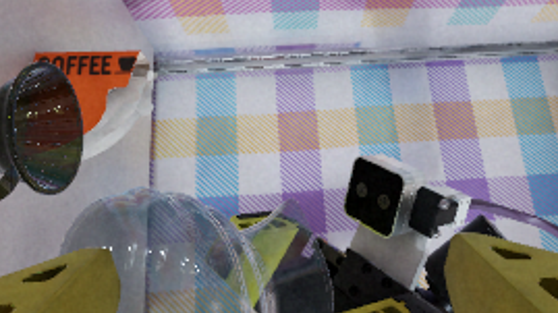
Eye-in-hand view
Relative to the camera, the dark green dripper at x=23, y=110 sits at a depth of 396 mm.
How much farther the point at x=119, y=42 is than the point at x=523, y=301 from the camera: 682 mm.
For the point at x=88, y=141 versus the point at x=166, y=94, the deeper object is the point at x=166, y=94.
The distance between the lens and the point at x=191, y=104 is 980 mm.
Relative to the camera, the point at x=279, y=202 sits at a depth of 918 mm.
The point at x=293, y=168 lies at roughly 933 mm from the camera.
